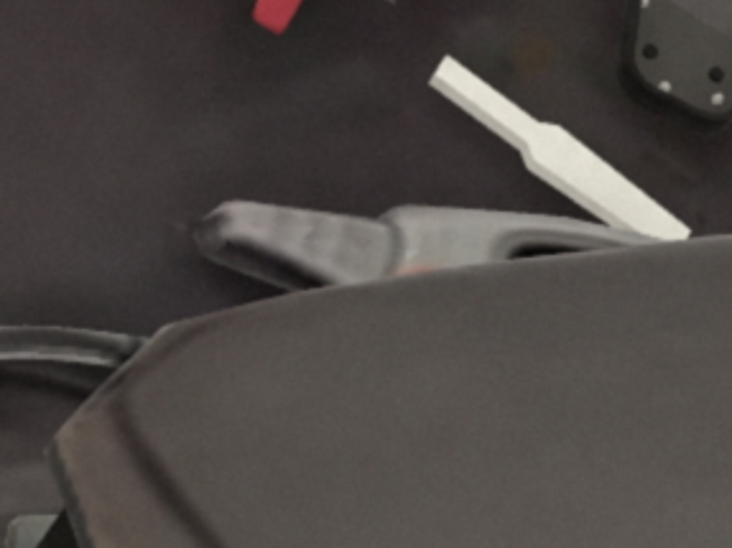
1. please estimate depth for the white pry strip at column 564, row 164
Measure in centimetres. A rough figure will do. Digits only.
59
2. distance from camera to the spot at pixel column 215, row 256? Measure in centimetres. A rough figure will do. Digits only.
55
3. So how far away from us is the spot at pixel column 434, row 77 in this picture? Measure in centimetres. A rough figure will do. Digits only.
59
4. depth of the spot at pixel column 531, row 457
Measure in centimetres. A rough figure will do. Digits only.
42
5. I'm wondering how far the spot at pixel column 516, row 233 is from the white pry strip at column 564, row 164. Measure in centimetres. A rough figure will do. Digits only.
4
